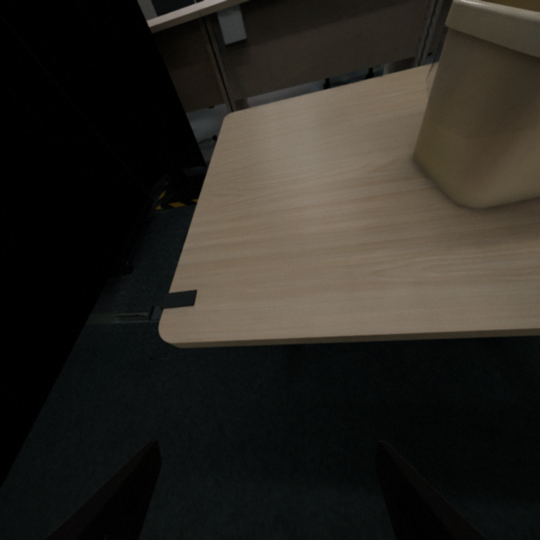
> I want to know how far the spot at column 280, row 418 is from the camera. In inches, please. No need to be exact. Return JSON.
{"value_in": 27}
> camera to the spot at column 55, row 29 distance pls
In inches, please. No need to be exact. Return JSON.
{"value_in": 39}
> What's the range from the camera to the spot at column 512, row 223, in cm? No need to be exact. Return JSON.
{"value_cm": 23}
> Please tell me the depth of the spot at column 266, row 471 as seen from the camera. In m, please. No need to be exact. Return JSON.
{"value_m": 0.62}
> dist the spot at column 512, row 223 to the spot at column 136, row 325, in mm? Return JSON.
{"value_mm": 1211}
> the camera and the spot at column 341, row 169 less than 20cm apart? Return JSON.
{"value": false}
